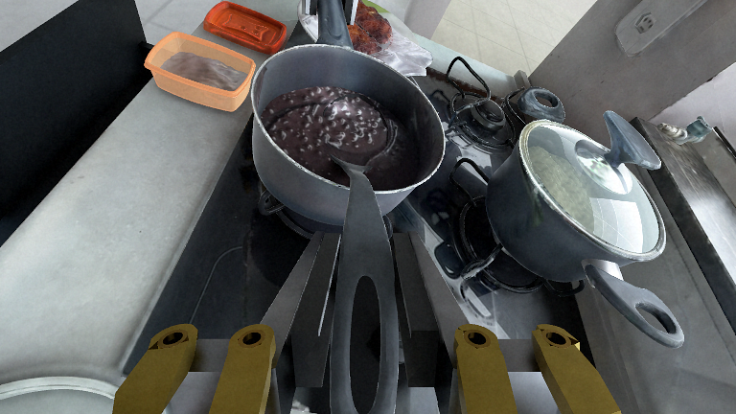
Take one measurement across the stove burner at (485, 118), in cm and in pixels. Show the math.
Actual span ≈ 5.9 cm
Edges: (471, 114), (504, 125)
Span in the image = √((504 − 471)² + (125 − 114)²) = 35 px
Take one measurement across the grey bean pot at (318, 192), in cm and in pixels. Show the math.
Actual span ≈ 16.1 cm
Edges: (270, 56), (399, 202)
Span in the image = √((399 − 270)² + (202 − 56)²) = 195 px
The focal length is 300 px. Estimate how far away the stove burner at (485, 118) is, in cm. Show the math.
Depth = focal length × actual span / span in the image = 300 × 5.9 / 35 = 50.6 cm
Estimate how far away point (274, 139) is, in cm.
25.1
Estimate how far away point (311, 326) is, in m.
0.081
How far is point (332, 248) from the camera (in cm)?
12.7
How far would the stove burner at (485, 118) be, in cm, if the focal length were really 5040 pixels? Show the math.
Depth = focal length × actual span / span in the image = 5040 × 5.9 / 35 = 849.6 cm
